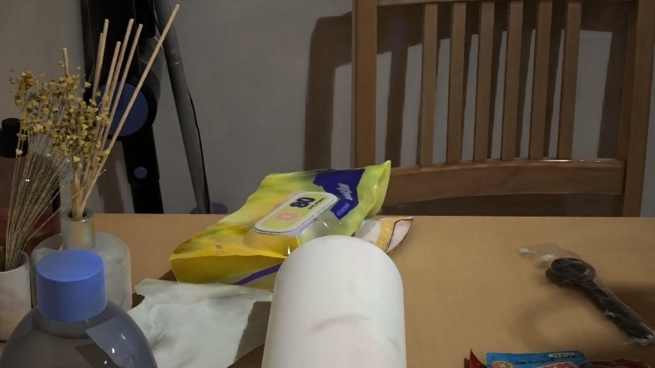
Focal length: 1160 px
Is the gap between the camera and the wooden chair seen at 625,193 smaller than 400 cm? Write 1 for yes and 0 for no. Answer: 1
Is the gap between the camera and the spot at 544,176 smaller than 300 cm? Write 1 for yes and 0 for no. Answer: 1
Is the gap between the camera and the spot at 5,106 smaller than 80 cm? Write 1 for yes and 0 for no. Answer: 0
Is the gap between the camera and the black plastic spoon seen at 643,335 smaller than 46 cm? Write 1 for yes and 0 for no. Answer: 0
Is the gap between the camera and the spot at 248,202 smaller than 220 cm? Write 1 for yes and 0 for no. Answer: 1
